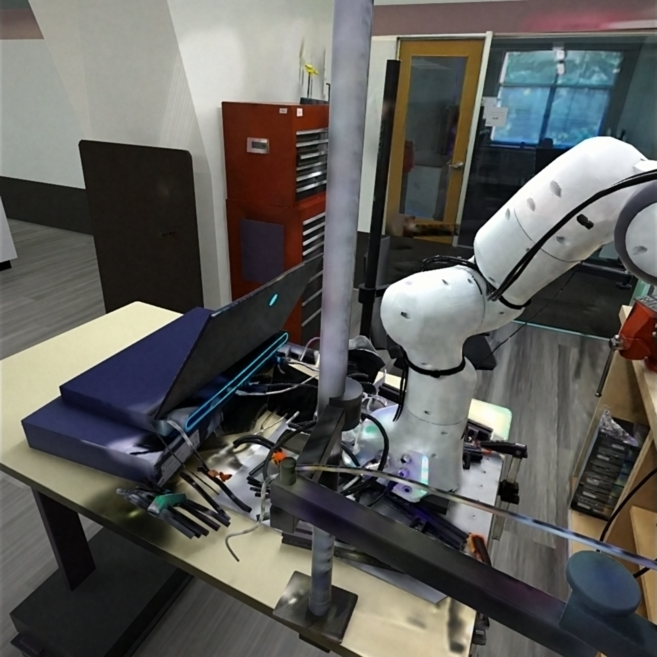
distance from camera to the laptop at column 189, row 358?
Answer:
73.2 centimeters
distance from camera to the dark blue box at column 70, row 422?
Answer:
85.9 centimeters
distance from camera to the spot at pixel column 231, row 344?
Answer:
86.7 centimeters
distance from camera to the spot at pixel column 342, row 149?
Answer:
34.9 centimeters
